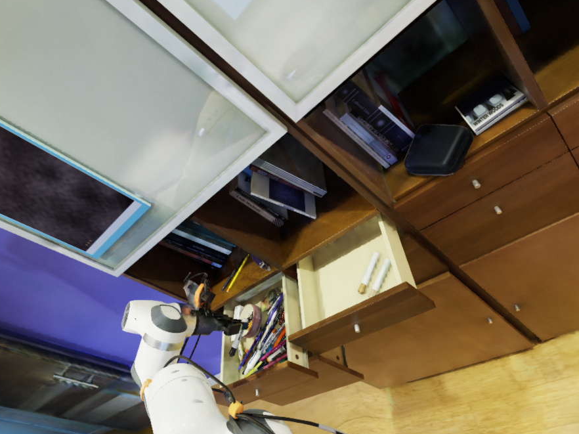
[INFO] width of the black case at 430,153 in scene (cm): 13
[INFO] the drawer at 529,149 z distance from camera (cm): 79
